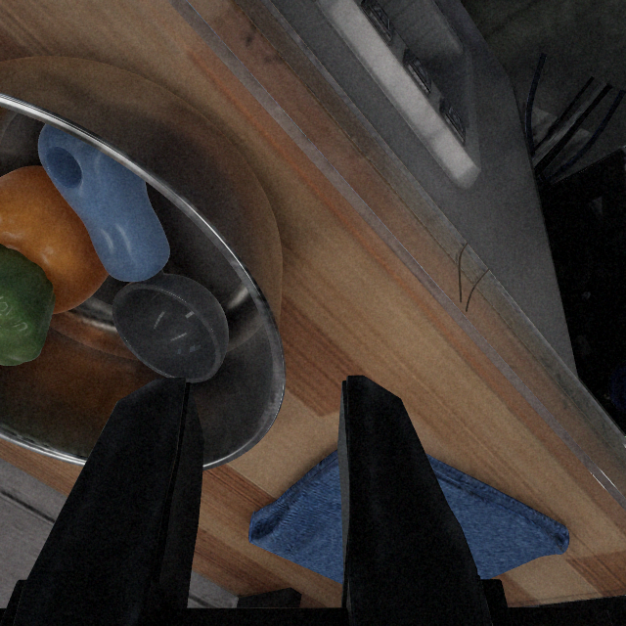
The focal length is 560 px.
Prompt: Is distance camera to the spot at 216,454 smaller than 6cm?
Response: No.

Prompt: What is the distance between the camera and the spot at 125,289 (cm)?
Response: 15.8

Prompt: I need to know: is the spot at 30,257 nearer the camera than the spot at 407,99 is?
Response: Yes.

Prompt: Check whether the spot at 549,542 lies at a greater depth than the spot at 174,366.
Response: Yes.

